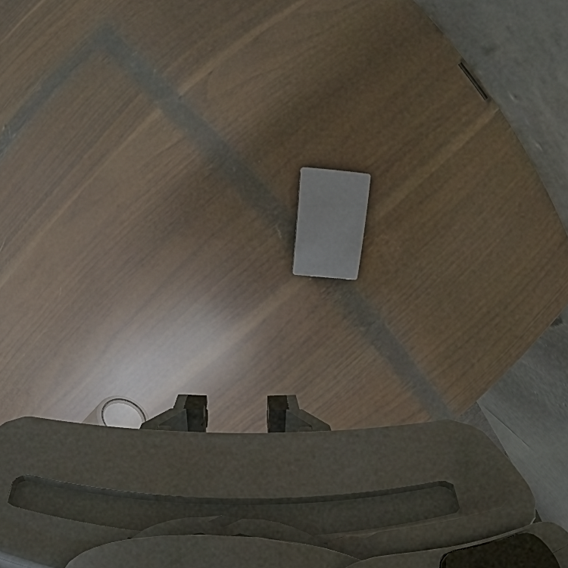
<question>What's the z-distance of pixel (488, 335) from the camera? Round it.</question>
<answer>approx. 32 centimeters</answer>
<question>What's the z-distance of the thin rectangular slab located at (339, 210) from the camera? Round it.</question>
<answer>approx. 28 centimeters</answer>
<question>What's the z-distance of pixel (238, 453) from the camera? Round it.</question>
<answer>approx. 12 centimeters</answer>
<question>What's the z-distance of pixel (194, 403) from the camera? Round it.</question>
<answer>approx. 17 centimeters</answer>
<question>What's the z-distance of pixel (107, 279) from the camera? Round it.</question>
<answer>approx. 28 centimeters</answer>
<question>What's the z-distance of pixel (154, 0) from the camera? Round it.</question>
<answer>approx. 23 centimeters</answer>
